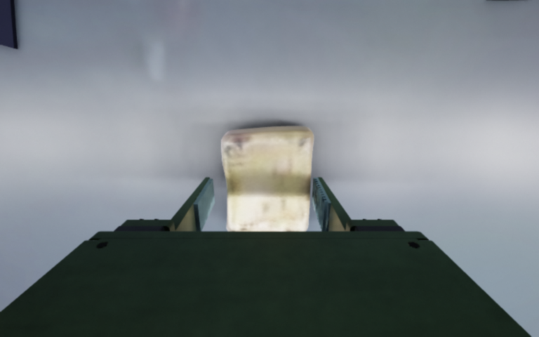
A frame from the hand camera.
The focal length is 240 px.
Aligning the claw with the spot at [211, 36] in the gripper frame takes 0.04 m left and 0.12 m up.
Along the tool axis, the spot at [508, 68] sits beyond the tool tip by 0.02 m.
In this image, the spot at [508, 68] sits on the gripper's right.
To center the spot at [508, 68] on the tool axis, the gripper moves 0.20 m right and 0.10 m up.
